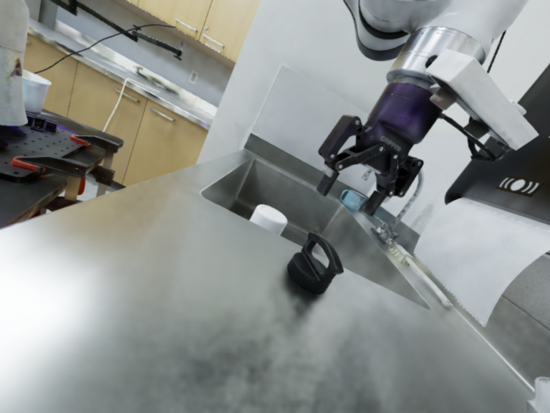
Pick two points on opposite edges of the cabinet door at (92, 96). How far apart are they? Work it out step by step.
Physical size ≈ 30.5 cm
Edges: (73, 89), (115, 105)
Size in pixels = √((115 - 73)² + (105 - 89)²) = 45 px
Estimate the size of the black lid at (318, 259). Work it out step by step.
Physical size ≈ 7.4 cm
Edges: (296, 283), (332, 245)
Size in pixels = √((332 - 296)² + (283 - 245)²) = 52 px
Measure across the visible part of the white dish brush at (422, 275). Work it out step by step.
Physical size ≈ 25.0 cm
Edges: (394, 247), (452, 306)
Size in pixels = √((452 - 394)² + (306 - 247)²) = 83 px
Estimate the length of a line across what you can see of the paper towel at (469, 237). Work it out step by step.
Physical size ≈ 18.3 cm
Edges: (439, 211), (516, 276)
Size in pixels = √((516 - 439)² + (276 - 211)²) = 101 px
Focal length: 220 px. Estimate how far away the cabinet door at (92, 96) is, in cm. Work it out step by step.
Depth = focal length · physical size / size in pixels = 220 · 30.5 / 45 = 149.1 cm
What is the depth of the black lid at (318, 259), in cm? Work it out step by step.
Depth = focal length · physical size / size in pixels = 220 · 7.4 / 52 = 31.3 cm
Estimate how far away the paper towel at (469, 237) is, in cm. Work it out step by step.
Depth = focal length · physical size / size in pixels = 220 · 18.3 / 101 = 39.9 cm
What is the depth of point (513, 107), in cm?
20.0
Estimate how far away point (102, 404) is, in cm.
12.0
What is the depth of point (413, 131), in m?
0.26
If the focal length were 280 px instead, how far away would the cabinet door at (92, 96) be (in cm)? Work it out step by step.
Depth = focal length · physical size / size in pixels = 280 · 30.5 / 45 = 189.8 cm
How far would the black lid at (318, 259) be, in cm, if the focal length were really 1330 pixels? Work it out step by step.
Depth = focal length · physical size / size in pixels = 1330 · 7.4 / 52 = 189.3 cm
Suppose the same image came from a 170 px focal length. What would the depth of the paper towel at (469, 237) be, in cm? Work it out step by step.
Depth = focal length · physical size / size in pixels = 170 · 18.3 / 101 = 30.8 cm
